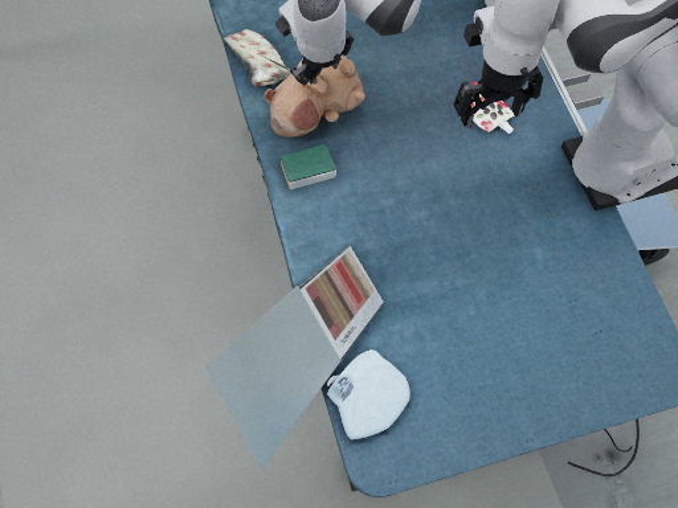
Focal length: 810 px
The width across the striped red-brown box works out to 0.18 m.
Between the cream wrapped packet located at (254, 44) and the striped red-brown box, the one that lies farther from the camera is the cream wrapped packet.
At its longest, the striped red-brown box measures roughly 0.37 m.
